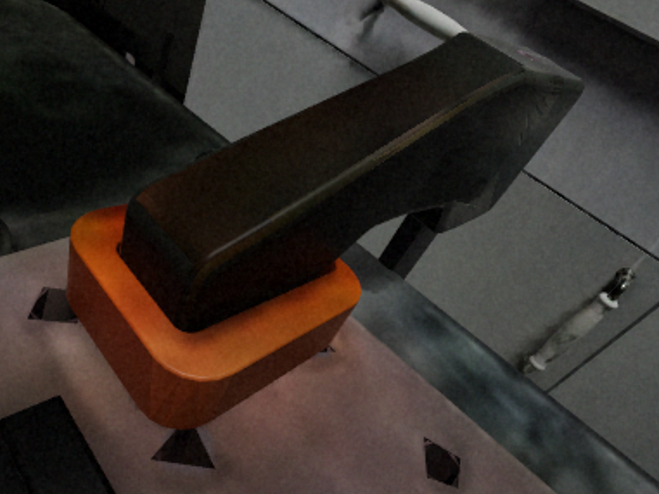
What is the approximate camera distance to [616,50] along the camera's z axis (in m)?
0.36

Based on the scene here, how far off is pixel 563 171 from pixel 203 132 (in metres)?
0.37

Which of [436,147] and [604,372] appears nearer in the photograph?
[436,147]

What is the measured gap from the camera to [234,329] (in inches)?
2.01

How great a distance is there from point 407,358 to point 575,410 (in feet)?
1.52

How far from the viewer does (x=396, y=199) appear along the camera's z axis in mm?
70

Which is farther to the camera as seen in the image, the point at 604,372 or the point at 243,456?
the point at 604,372

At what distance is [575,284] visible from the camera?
0.43 m

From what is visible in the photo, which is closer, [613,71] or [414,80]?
[414,80]

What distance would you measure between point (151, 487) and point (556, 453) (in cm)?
8.2

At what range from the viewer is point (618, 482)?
9.3 cm

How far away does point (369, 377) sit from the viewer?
0.07 meters

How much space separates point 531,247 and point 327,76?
28.7cm

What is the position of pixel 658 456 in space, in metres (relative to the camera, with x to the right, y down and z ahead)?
(0.319, 0.204, 0.433)

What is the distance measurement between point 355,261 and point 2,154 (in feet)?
0.27

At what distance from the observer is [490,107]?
7.1 cm

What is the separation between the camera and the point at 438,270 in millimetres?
504

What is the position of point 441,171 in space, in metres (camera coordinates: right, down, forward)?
(0.019, -0.013, 0.077)

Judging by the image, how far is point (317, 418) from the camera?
60 mm

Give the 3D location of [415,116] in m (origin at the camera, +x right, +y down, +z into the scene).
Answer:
(0.012, -0.018, 0.061)

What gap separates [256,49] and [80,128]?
0.49 metres

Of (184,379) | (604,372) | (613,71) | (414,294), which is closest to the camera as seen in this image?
(184,379)

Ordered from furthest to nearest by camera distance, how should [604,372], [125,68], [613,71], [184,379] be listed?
1. [604,372]
2. [613,71]
3. [125,68]
4. [184,379]
